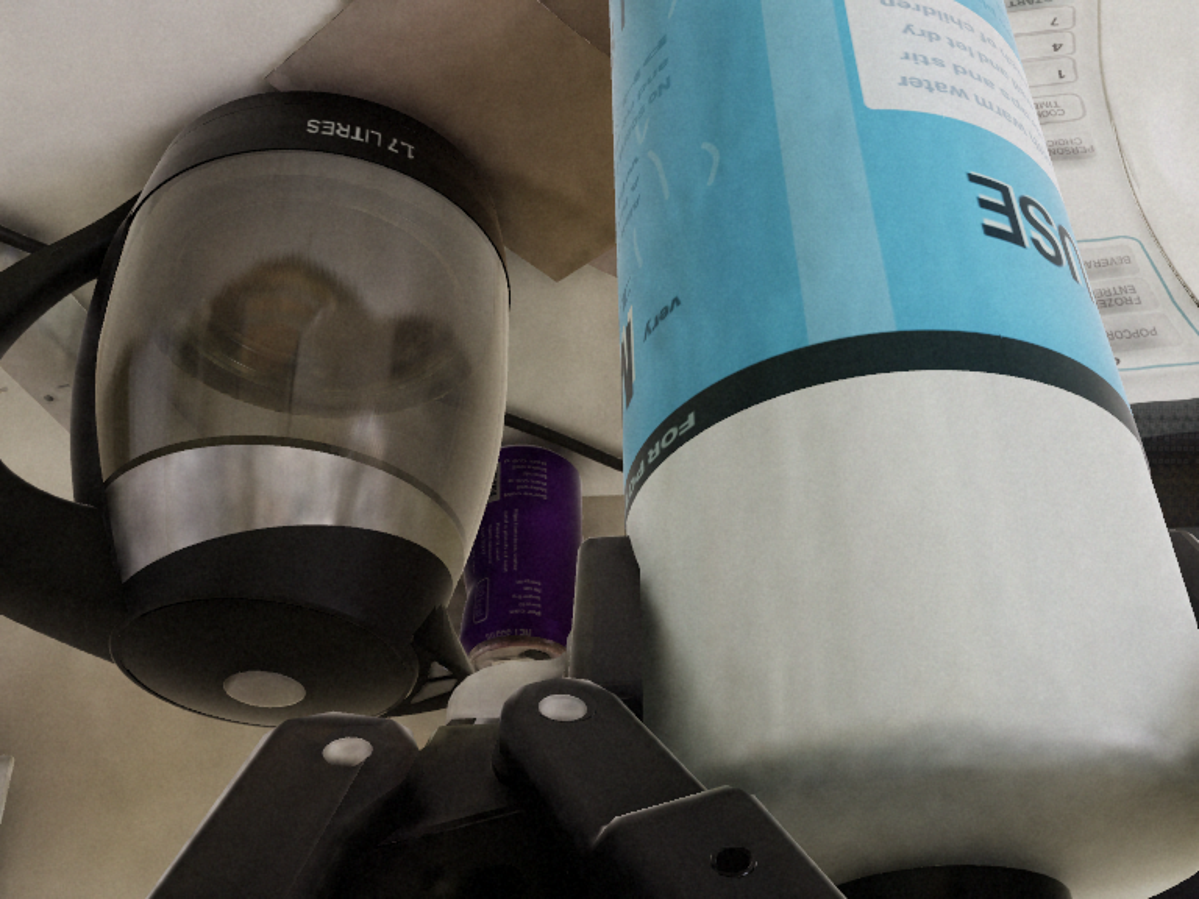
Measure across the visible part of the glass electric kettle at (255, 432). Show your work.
Physical size ≈ 23.3 cm
Endpoints: (255, 108), (255, 727)
Size in pixels = 727 - 108 = 619 px
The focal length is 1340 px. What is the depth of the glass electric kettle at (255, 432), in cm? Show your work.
Depth = focal length · physical size / size in pixels = 1340 · 23.3 / 619 = 50.4 cm
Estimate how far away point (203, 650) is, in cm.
44.5
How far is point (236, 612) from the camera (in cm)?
43.1
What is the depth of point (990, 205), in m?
0.153
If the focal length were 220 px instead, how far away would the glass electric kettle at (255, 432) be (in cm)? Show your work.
Depth = focal length · physical size / size in pixels = 220 · 23.3 / 619 = 8.3 cm
